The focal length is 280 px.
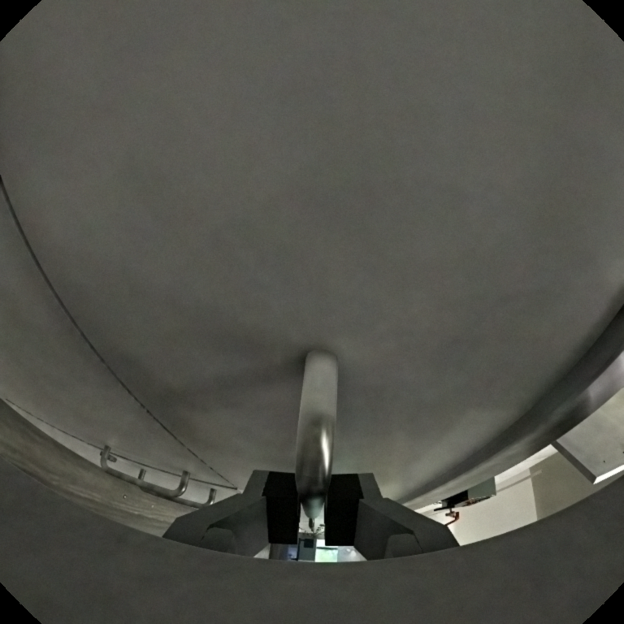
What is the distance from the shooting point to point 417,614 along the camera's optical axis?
0.059ft

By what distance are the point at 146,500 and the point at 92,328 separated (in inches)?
54.08

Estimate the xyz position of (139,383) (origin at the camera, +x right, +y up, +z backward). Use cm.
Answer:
(-6.4, -2.6, -8.9)

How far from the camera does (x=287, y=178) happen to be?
0.037 meters

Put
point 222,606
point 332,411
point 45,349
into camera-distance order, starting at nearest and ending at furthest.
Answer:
point 222,606
point 332,411
point 45,349

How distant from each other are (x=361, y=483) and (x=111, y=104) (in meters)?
0.101

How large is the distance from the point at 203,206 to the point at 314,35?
30 mm

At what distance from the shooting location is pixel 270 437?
0.361ft

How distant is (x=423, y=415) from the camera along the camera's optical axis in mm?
86

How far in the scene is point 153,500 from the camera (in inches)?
38.58

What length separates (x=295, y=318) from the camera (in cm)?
5.8

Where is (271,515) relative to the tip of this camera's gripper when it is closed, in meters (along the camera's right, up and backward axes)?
(-0.011, 0.003, 0.018)

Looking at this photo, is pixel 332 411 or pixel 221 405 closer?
pixel 332 411

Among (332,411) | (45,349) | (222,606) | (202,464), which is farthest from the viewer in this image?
(202,464)

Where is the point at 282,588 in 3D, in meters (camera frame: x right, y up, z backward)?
(-0.004, -0.036, -0.024)

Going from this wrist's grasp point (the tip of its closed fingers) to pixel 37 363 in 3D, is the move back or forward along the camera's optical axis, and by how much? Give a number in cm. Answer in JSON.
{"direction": "forward", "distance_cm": 2.3}

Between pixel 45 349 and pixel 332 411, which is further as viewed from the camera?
pixel 45 349

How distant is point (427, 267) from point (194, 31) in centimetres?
5.1

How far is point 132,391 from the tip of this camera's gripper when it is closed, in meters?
0.079

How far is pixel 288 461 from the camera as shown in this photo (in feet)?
0.449

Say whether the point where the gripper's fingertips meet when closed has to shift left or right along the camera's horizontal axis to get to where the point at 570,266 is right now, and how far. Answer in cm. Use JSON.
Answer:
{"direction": "right", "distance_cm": 5.2}

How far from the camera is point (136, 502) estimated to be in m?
0.853

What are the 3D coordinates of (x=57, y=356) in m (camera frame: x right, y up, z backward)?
(-0.113, -0.020, -0.089)

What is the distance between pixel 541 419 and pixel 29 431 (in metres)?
0.940

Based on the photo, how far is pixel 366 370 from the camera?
0.069 meters

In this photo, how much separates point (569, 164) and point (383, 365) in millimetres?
58

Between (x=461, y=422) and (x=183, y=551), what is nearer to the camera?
(x=183, y=551)
